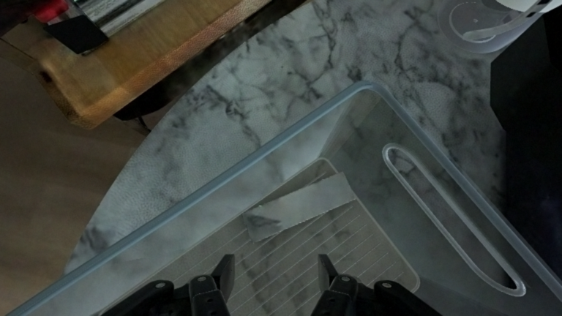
How much greater is the camera distance to the point at column 200, row 129 than to the flat rectangular strip @ column 287, row 216?
0.040 meters.
How much greater is the camera distance to the point at column 169, row 96 than to the point at column 82, row 259?
0.149 meters.
Is the point at column 49, row 71 at less than 0.1 meters from the camera? Reply YES or NO.
NO.
How far from the camera would you say the point at column 308, row 50 is?
0.249 meters.
Guess how far the point at column 480, row 65 is from the lens.
0.243 meters.
